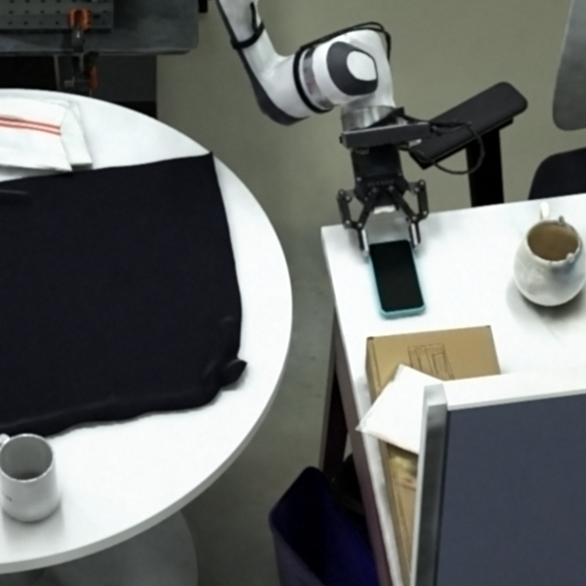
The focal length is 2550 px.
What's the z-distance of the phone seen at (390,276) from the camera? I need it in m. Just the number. 3.9
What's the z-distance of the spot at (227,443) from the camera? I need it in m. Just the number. 3.7
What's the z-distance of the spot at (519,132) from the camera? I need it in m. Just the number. 5.1
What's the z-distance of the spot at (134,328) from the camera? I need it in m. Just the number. 3.8
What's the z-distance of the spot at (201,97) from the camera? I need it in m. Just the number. 5.1
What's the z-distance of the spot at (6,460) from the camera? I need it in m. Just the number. 3.6
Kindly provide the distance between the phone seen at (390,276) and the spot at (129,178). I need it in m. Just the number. 0.4
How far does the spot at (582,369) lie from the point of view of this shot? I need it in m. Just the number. 3.1
